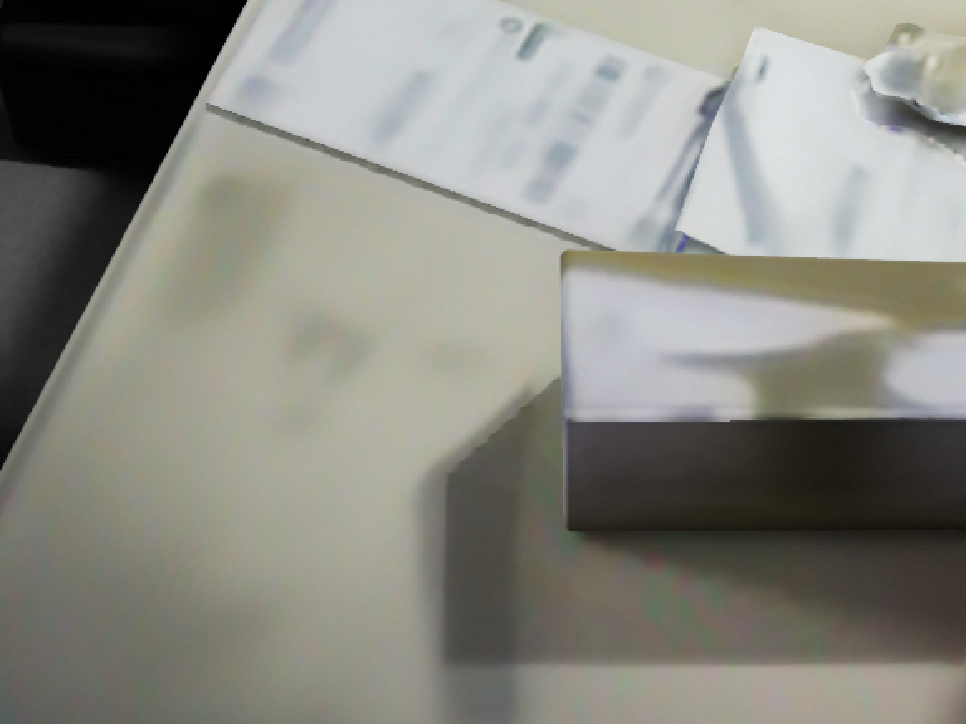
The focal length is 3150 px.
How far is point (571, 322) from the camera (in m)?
0.849
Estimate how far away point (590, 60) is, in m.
0.977
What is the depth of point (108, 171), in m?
1.642
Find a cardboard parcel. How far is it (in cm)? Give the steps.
Position in the image: (935, 402)
Endpoints: (821, 257), (821, 530)
Span in the image = 530 - 257 = 273 px
True span ≈ 7.7 cm
Depth = focal length · true span / span in the image = 3150 · 7.7 / 273 = 88.8 cm
